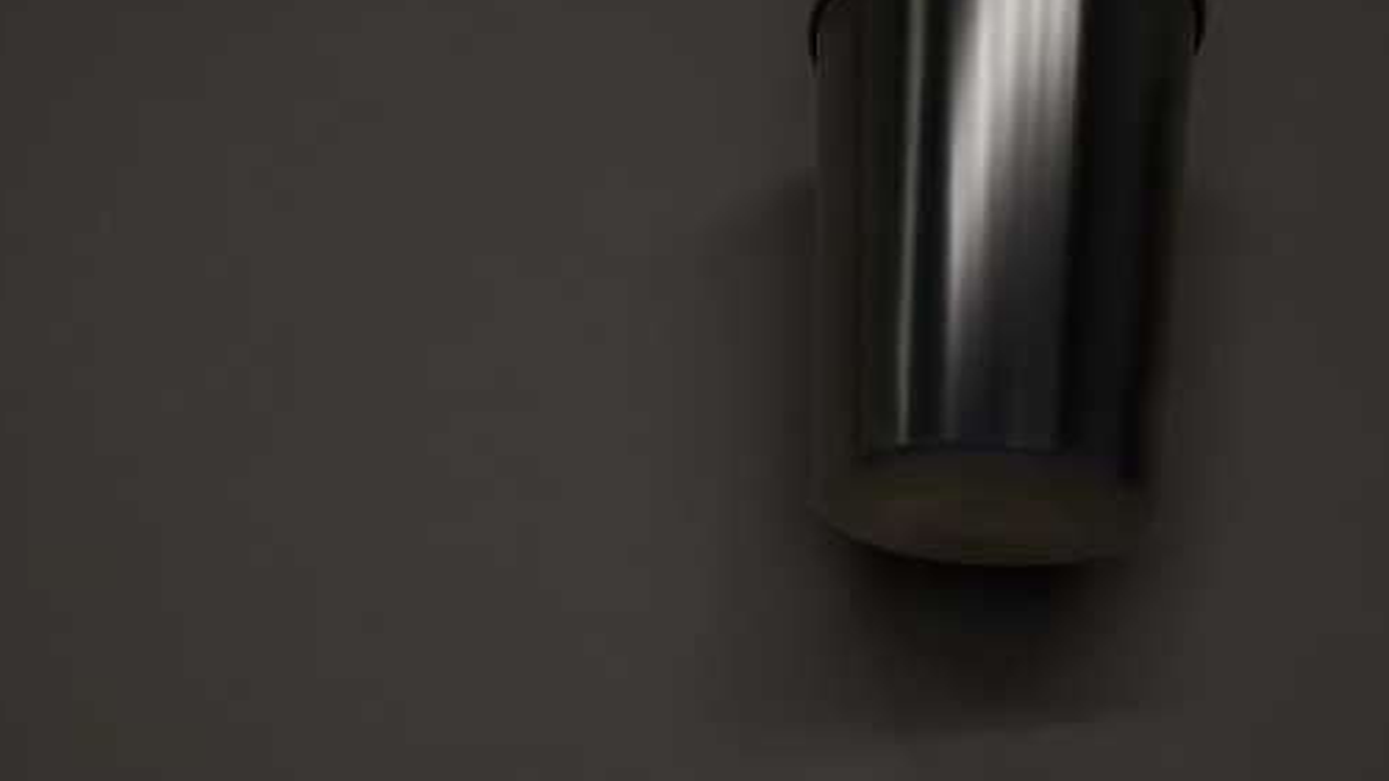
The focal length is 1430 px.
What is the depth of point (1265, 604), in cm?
21.2
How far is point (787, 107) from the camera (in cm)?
27.0
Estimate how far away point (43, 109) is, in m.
0.305
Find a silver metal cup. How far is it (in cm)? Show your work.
Position in the image: (1054, 209)
Edge pixels: (816, 233), (1180, 233)
Size in pixels = 1180 - 816 = 364 px
Real size ~ 5.0 cm
Distance from the camera = focal length * real size / size in pixels = 1430 * 5.0 / 364 = 19.6 cm
